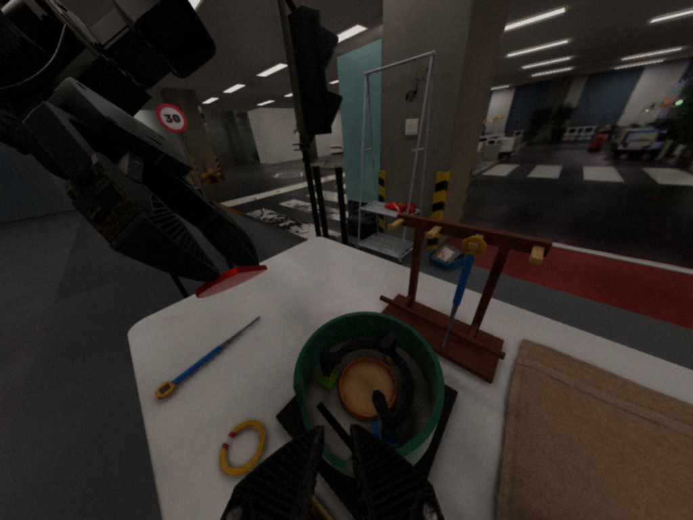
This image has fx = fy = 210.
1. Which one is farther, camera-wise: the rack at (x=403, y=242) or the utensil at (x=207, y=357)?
the rack
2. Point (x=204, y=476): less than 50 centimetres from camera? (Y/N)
Y
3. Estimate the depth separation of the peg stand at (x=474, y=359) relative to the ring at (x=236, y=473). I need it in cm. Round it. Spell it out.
nine centimetres
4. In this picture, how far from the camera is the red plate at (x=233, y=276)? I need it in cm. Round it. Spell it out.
fifteen centimetres
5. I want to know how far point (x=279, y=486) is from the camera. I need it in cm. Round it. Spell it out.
nine centimetres
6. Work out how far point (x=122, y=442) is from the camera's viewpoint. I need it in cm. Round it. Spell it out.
ninety-five centimetres
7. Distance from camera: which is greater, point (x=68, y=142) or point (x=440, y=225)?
point (x=440, y=225)
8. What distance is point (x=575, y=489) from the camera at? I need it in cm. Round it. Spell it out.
twenty-two centimetres
